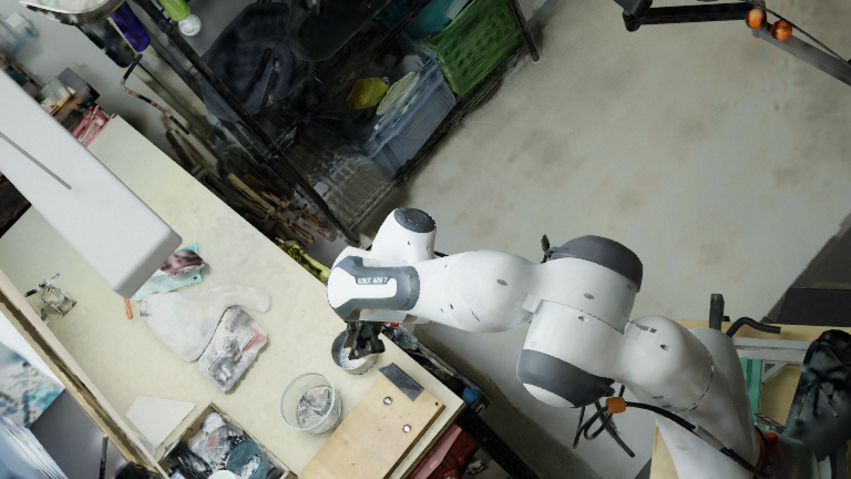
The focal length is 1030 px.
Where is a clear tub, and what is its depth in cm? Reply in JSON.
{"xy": [311, 406], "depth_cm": 193.2}
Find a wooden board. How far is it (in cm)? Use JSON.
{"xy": [392, 400], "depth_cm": 188.2}
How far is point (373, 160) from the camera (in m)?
3.053
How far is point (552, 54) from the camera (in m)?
3.306
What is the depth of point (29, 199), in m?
1.200
